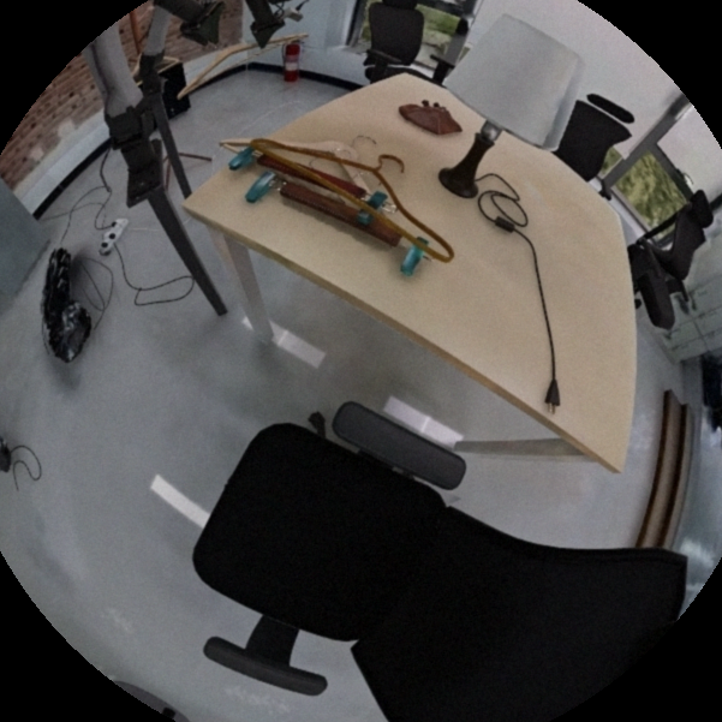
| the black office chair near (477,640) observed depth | 26.1 centimeters |
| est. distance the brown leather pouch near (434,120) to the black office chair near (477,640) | 105.0 centimeters |
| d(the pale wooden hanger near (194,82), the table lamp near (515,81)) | 83.8 centimeters |
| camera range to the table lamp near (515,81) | 19.9 centimeters |
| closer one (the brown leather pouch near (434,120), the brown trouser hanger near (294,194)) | the brown trouser hanger |
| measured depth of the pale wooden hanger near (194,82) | 42.5 centimeters |
